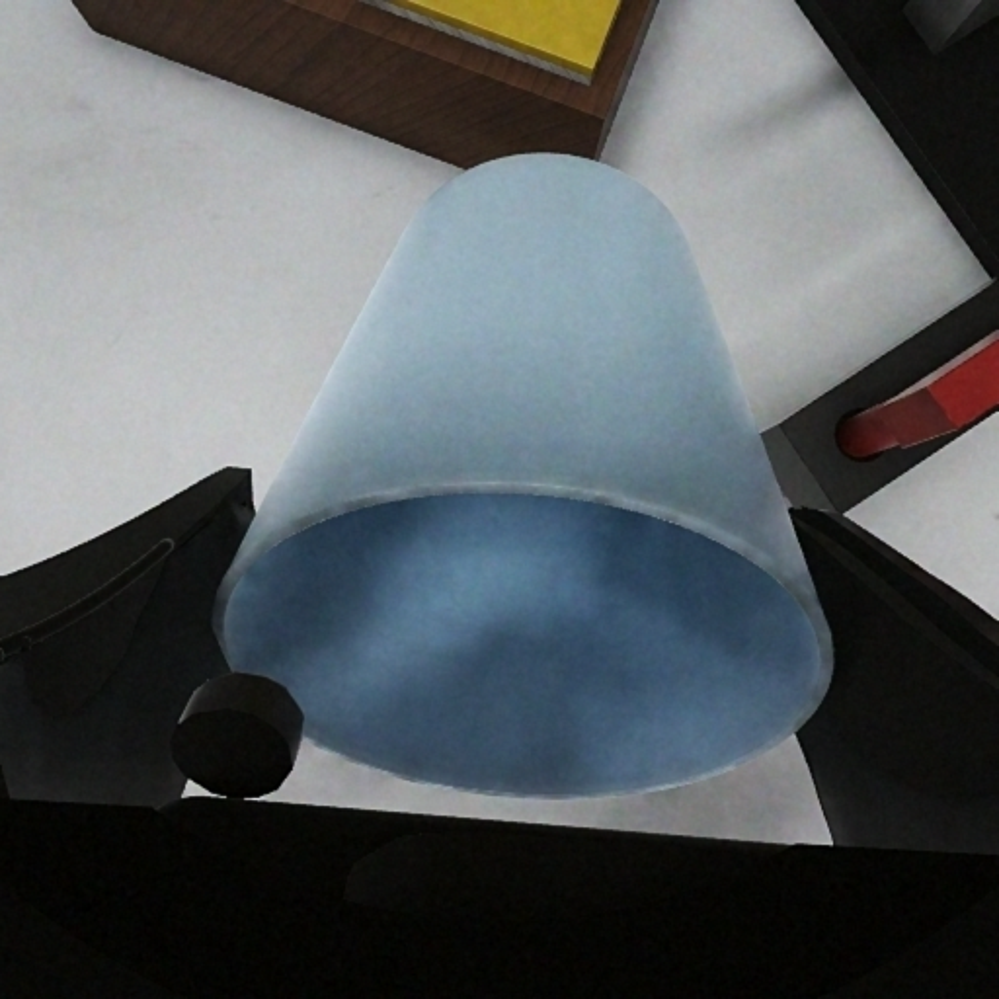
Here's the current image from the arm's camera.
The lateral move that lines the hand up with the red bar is 2.7 inches right.
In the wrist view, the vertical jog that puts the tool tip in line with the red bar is 0.3 inches up.
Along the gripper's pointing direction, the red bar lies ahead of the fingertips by 1.6 inches.
